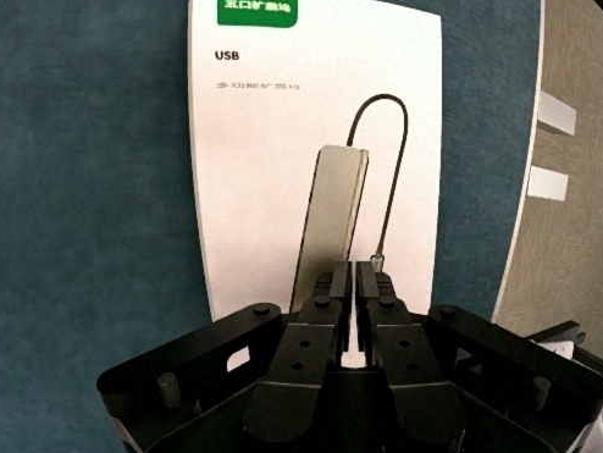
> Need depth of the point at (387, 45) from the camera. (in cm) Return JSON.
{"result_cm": 14.3}
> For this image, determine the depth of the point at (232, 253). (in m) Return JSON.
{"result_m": 0.141}
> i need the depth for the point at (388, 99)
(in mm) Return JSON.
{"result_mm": 150}
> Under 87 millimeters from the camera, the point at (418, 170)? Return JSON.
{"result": false}
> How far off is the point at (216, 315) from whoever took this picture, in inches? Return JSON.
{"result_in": 5.7}
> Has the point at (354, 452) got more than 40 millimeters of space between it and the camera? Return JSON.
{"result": true}
